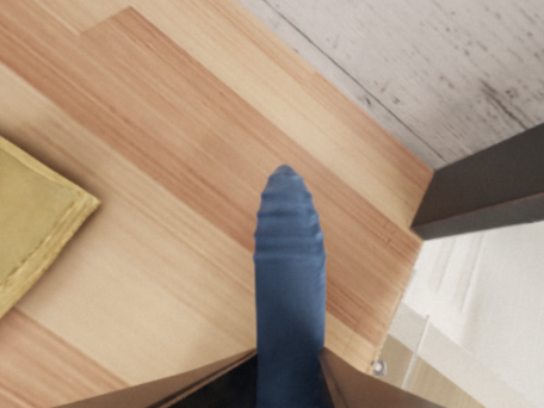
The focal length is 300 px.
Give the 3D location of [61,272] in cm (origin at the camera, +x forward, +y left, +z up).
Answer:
(12.7, 7.4, -2.3)

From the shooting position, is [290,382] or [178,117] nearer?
[290,382]

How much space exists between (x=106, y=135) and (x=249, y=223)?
2.85 inches

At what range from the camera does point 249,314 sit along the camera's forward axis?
139 mm

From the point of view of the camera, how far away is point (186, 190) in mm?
143

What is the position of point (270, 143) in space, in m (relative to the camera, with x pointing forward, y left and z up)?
(0.158, -0.001, 0.033)

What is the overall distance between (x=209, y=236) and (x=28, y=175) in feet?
0.219

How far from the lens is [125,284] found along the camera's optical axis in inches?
5.15

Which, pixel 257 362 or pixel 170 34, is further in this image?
pixel 170 34

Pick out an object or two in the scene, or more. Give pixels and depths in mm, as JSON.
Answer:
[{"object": "spoon", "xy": [278, 391], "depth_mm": 84}]

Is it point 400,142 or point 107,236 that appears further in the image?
point 400,142

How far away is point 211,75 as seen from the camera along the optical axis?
158 millimetres

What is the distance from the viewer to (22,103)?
13.5 cm

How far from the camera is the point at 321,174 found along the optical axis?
0.162 meters

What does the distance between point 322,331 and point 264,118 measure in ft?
0.363

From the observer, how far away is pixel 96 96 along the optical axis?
0.143 m

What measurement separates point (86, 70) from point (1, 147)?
0.151ft

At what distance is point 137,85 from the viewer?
148mm
